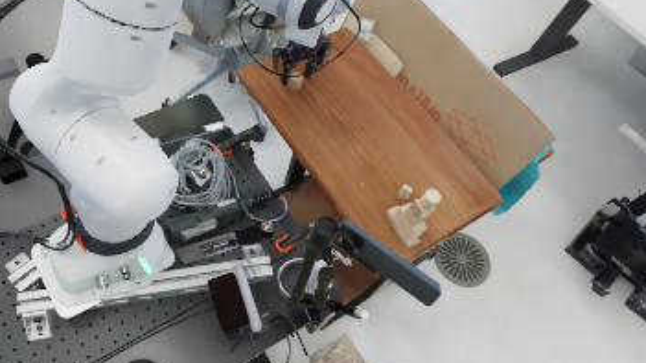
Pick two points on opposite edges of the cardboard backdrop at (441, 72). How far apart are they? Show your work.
Real size ~ 17.7 cm
Edge pixels: (414, 100), (467, 47)
Apparent size = sqrt((467 - 414)**2 + (100 - 47)**2) = 75 px
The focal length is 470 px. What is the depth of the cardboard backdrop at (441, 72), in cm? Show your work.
Depth = focal length * real size / apparent size = 470 * 17.7 / 75 = 110.9 cm
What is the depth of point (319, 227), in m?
0.66
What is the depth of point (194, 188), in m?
1.02
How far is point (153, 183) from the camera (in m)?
0.55
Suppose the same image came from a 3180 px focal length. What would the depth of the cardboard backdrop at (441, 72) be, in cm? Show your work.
Depth = focal length * real size / apparent size = 3180 * 17.7 / 75 = 750.5 cm
